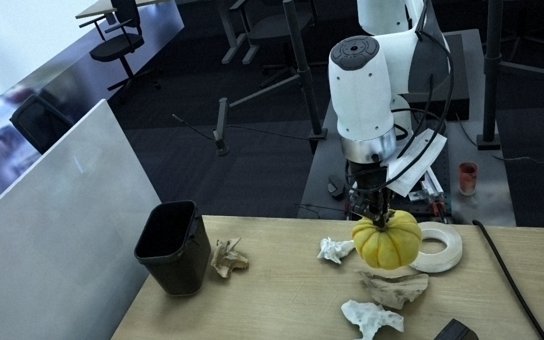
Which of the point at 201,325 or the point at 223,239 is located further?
the point at 223,239

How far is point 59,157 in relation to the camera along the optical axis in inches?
38.09

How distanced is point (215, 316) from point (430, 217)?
646 millimetres

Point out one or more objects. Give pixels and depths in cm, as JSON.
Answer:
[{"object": "white crumpled tissue", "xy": [336, 248], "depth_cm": 104.6}, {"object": "large tape roll", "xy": [439, 262], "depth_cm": 95.6}, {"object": "red cup", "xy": [465, 176], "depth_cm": 120.8}, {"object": "black cable", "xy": [502, 265], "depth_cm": 91.6}, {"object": "brown paper", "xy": [410, 289], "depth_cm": 92.8}, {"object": "yellow pumpkin", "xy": [378, 248], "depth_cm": 80.7}]

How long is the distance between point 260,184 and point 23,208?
1895mm

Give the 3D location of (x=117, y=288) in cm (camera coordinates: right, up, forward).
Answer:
(-39.8, -30.6, 113.3)

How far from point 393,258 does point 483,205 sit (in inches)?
21.97

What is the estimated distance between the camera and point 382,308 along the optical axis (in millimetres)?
920

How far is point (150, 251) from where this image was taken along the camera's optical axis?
1.09 meters

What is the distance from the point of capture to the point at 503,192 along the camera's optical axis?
1233 millimetres

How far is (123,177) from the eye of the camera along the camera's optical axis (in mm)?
1157

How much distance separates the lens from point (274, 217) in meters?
2.46

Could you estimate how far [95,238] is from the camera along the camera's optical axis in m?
1.06

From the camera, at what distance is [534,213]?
2039 mm

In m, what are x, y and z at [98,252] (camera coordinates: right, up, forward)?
(-0.424, -0.201, 1.070)

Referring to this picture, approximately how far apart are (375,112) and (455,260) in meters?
0.51

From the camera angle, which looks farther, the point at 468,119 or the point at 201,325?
the point at 468,119
